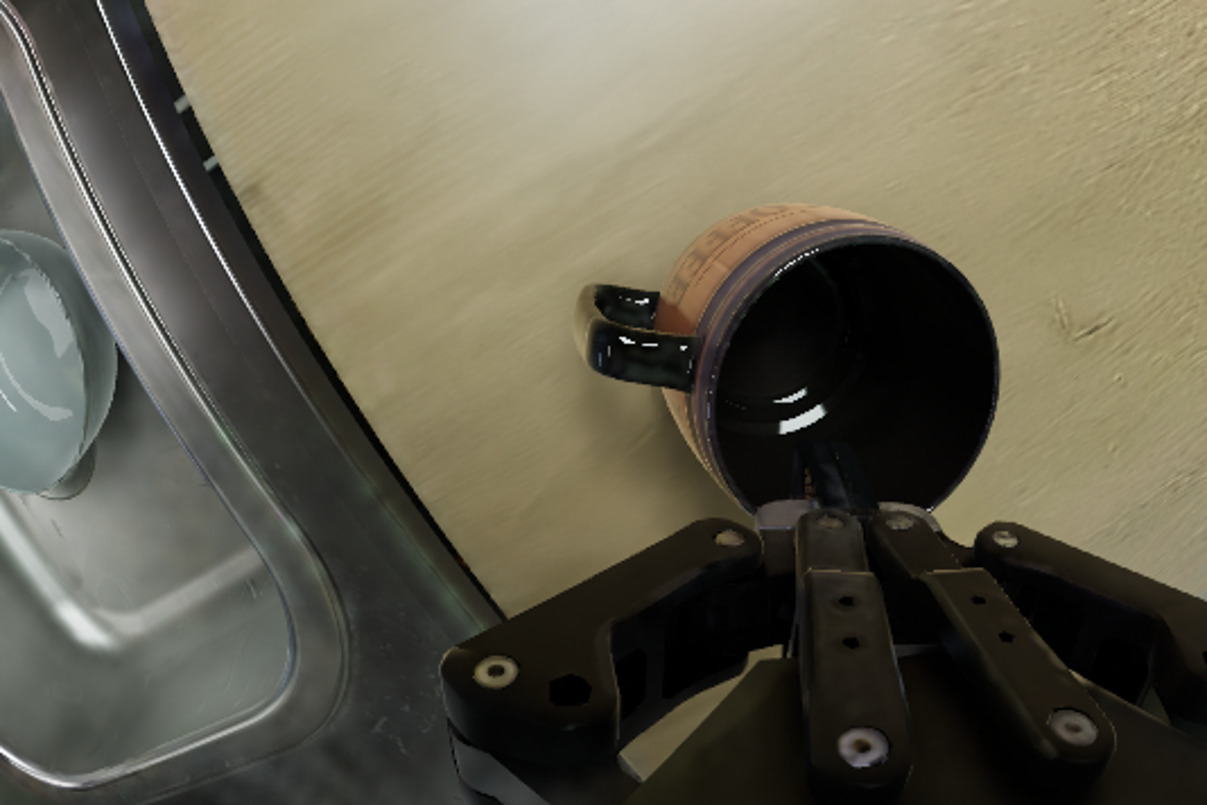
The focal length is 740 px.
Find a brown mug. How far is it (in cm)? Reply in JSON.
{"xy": [821, 319], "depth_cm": 28.7}
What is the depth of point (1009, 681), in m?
0.077
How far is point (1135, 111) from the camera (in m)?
0.288
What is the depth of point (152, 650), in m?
0.440
